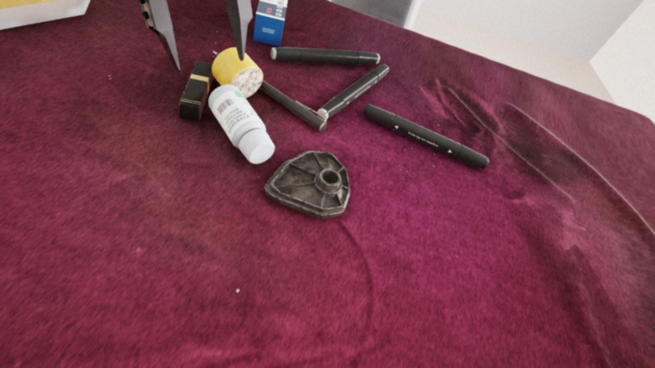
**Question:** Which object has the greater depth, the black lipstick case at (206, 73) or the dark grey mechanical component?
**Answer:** The black lipstick case

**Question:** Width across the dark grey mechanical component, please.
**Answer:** Around 6.8 centimetres

